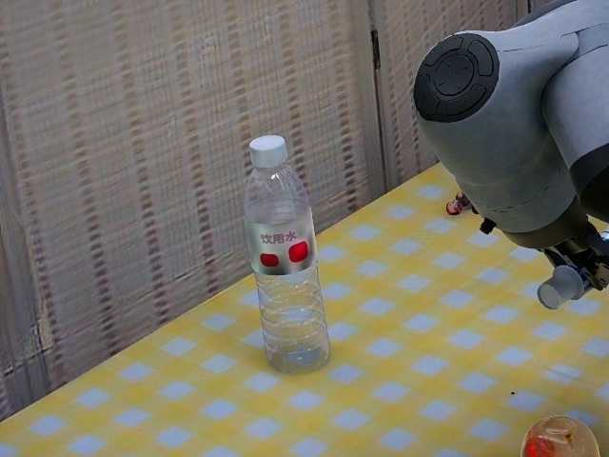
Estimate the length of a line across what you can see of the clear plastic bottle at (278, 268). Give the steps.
Physical span ≈ 5.8 cm
Edges: (254, 272), (316, 263)
Span in the image = √((316 − 254)² + (272 − 263)²) = 63 px
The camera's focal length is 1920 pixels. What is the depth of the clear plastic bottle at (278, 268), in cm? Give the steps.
Depth = focal length × physical span / span in the image = 1920 × 5.8 / 63 = 176.8 cm
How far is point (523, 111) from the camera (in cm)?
137.8
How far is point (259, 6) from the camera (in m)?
2.041
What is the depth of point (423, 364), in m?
1.781
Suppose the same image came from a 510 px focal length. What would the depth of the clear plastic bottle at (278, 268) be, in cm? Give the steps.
Depth = focal length × physical span / span in the image = 510 × 5.8 / 63 = 47.0 cm
